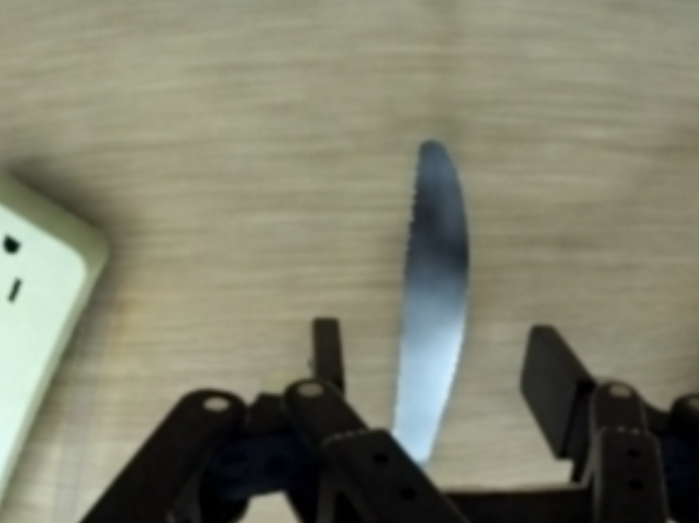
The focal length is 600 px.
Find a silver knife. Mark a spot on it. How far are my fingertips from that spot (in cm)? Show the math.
Where the fingertips would meet: at (431, 347), depth: about 16.9 cm
Silver knife: at (433, 367), depth: about 19.1 cm
Ahead = object depth - fingertip depth = 19.1 - 16.9 = 2.2 cm
Right of the fingertips: about 0.6 cm
Down from the fingertips: about 0.8 cm
Distance = sqrt(ahead^2 + right^2 + down^2) = sqrt(2.2^2 + 0.6^2 + 0.8^2) = 2.4 cm
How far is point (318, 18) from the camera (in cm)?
15.4
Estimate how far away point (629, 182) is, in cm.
16.7
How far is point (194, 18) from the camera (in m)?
0.155
